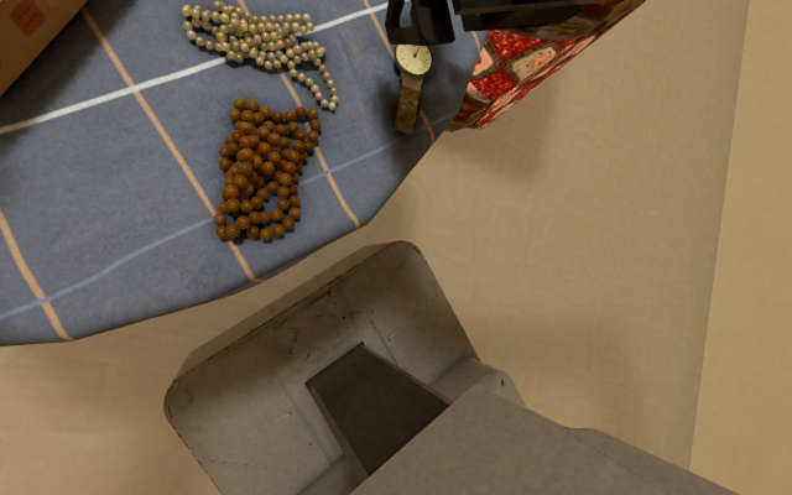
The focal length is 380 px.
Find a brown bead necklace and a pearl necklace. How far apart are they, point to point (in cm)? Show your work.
Brown bead necklace: at (254, 166), depth ≈ 25.0 cm
Pearl necklace: at (236, 26), depth ≈ 25.6 cm
Gap in the image plane ≈ 9.6 cm
Depth gap = 25.6 − 25.0 = 0.6 cm
Straight-line distance = √(gap in the image plane² + depth gap²) = √(9.6² + 0.6²) = 9.6 cm
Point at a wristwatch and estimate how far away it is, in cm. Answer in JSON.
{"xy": [415, 58], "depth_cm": 31.0}
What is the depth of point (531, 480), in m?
0.247
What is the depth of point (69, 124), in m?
0.231
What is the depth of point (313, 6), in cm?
29.0
